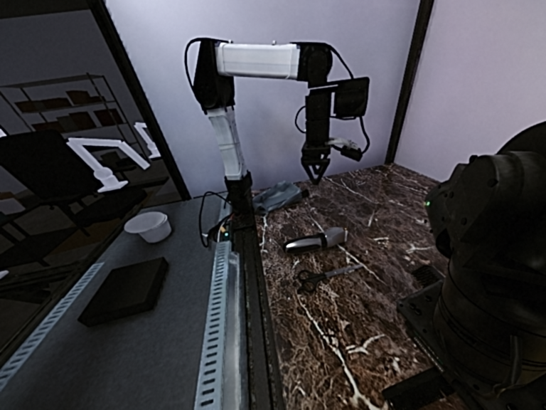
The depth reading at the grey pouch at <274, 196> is 70.4 centimeters.
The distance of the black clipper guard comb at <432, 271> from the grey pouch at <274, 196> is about 50.7 centimeters.
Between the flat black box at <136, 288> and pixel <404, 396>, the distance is 48.4 centimeters.
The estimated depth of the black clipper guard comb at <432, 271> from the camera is 35.3 centimeters.
